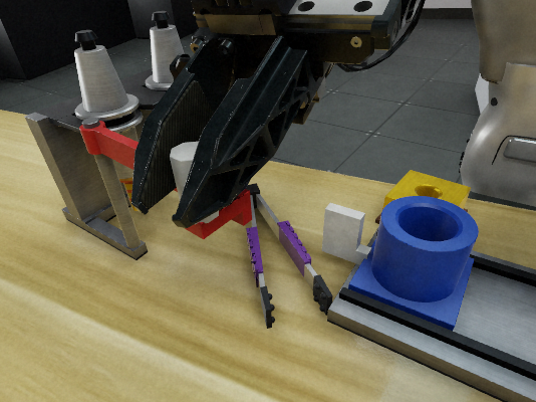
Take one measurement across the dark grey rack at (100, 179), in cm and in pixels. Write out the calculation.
Real span ≈ 12.8 cm
Endpoints: (69, 99), (132, 258)
Apparent span = sqrt((132 - 69)^2 + (258 - 99)^2) = 171 px
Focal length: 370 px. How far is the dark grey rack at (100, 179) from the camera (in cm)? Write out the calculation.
Depth = focal length * real span / apparent span = 370 * 12.8 / 171 = 27.7 cm
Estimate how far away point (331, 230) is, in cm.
24.5
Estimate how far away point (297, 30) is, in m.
0.132
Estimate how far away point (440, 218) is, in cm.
21.7
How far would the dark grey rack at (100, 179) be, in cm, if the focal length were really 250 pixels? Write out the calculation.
Depth = focal length * real span / apparent span = 250 * 12.8 / 171 = 18.7 cm
